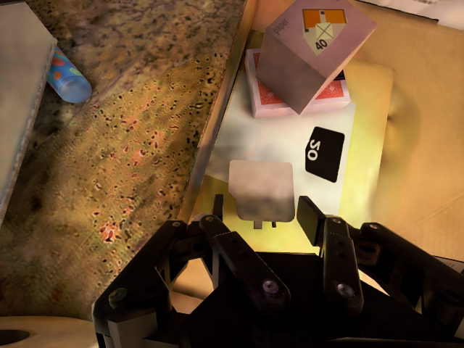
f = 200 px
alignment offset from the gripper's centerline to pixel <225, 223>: Left by 0.029 metres; down by 0.025 metres
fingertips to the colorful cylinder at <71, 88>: Left by 0.188 metres; up by 0.094 metres; forward by 0.075 metres
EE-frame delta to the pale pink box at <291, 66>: Right by 0.021 metres; up by 0.104 metres; forward by 0.013 metres
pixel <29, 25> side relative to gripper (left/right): Left
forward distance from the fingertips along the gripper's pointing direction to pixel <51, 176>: 0.055 metres
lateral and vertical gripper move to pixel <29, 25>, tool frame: Left by 0.202 metres; up by 0.145 metres
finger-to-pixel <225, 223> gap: 0.039 metres
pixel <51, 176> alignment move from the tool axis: Left by 0.215 metres; up by 0.006 metres
